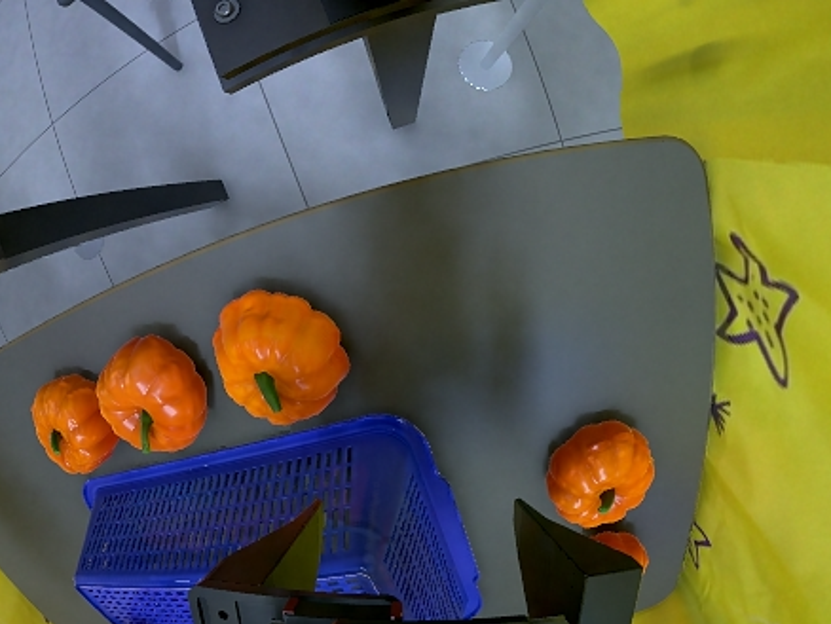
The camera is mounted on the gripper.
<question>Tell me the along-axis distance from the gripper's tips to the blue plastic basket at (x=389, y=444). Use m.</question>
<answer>Approximately 0.097 meters</answer>
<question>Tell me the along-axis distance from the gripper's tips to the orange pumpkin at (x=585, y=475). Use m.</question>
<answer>Approximately 0.073 meters</answer>
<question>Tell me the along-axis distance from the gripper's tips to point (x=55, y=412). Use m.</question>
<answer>Approximately 0.059 meters</answer>
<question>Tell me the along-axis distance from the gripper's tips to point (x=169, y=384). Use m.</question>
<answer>Approximately 0.052 meters</answer>
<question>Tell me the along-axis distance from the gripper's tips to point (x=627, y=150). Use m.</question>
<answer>Approximately 0.033 meters</answer>
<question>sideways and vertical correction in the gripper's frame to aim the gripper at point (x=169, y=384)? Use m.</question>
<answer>Left: 0.149 meters; up: 0.061 meters</answer>
